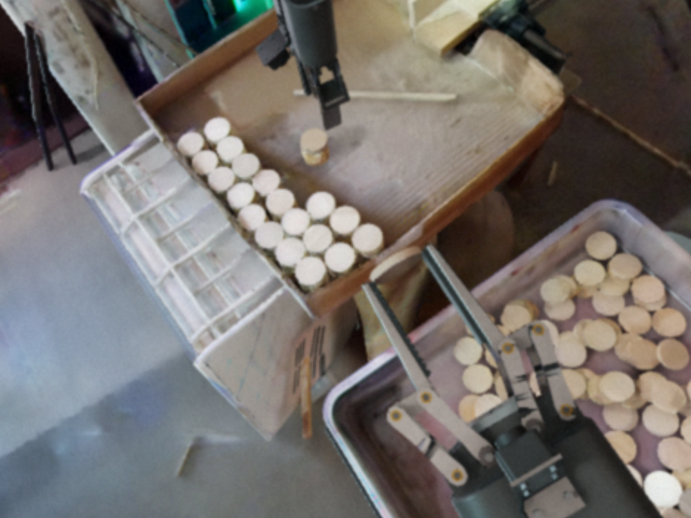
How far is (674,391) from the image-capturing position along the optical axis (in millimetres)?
683

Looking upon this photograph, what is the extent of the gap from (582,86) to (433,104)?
93.4 centimetres

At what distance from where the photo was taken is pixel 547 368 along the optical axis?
0.335 metres

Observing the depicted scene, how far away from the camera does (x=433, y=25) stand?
0.856 metres

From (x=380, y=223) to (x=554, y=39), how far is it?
1.171 meters

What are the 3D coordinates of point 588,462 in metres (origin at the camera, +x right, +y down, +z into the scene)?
(0.123, 0.103, 0.319)

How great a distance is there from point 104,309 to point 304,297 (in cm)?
91.7

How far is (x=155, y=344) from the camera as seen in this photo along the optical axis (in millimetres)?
1376

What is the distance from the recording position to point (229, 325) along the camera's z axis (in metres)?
0.751

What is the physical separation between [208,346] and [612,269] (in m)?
0.495

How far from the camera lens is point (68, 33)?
3.608 feet

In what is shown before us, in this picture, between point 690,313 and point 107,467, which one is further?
point 107,467

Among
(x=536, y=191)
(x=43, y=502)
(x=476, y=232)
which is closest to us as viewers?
(x=476, y=232)

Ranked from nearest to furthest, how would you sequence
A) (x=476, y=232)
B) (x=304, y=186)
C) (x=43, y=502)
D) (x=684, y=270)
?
(x=684, y=270)
(x=304, y=186)
(x=476, y=232)
(x=43, y=502)

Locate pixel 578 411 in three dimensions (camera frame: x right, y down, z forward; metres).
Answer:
(0.123, 0.081, 0.332)

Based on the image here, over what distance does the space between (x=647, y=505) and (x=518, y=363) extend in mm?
90

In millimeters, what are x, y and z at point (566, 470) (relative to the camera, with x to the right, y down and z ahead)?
(112, 107, 319)

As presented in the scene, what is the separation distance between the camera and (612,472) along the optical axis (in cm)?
31.8

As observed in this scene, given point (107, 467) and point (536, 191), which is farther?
point (536, 191)

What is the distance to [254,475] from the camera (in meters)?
1.247

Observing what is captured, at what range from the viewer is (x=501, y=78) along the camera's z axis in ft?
2.711

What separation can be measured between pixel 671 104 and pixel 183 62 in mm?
1189

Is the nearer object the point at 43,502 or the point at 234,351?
the point at 234,351
